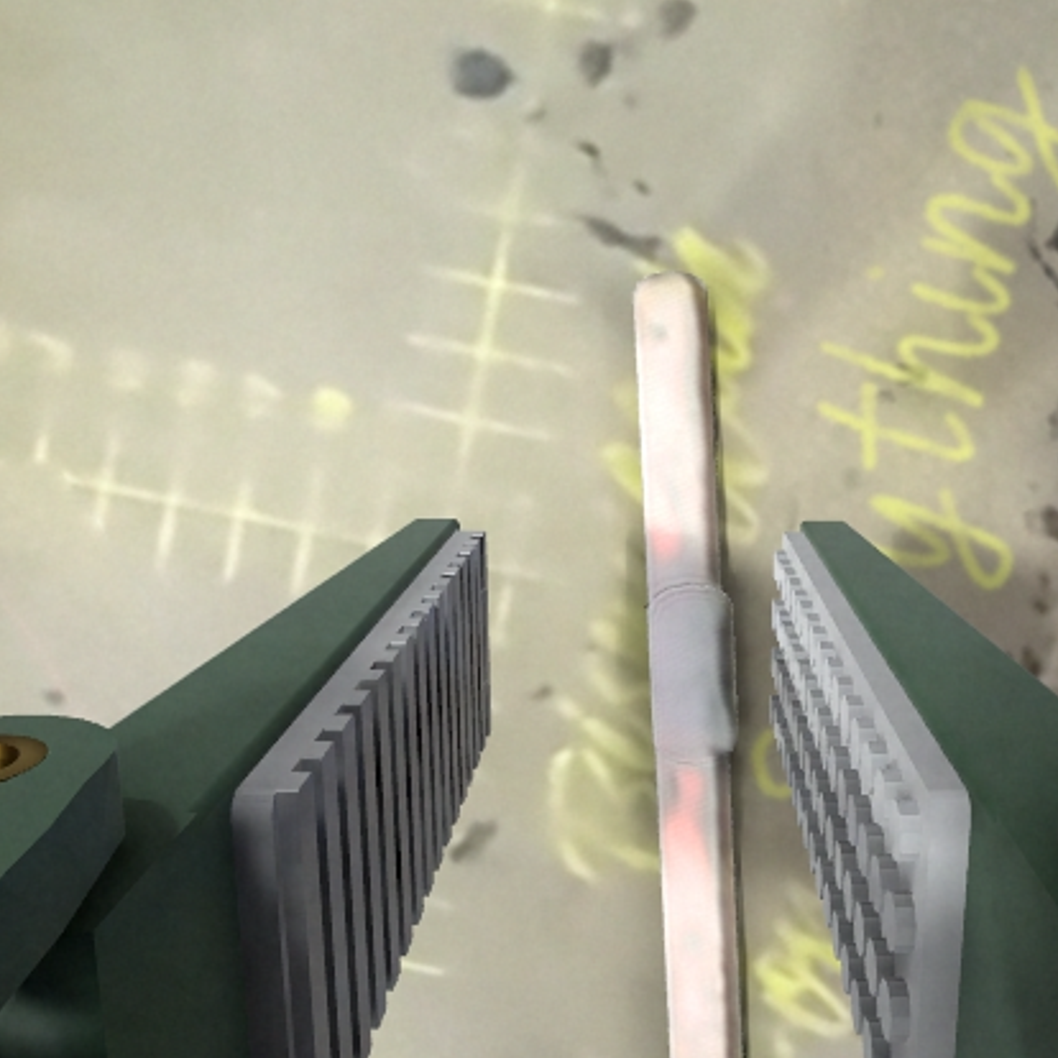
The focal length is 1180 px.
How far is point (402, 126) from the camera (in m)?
0.175
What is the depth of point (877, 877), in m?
0.065
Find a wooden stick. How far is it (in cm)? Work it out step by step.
Pixel: (683, 520)
Edges: (651, 690), (735, 686)
Size in pixels = √((735 - 651)² + (690 - 686)²) = 84 px
Physical size ≈ 1.2 cm
Distance = focal length · physical size / size in pixels = 1180 · 1.2 / 84 = 16.9 cm
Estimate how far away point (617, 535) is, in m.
0.178
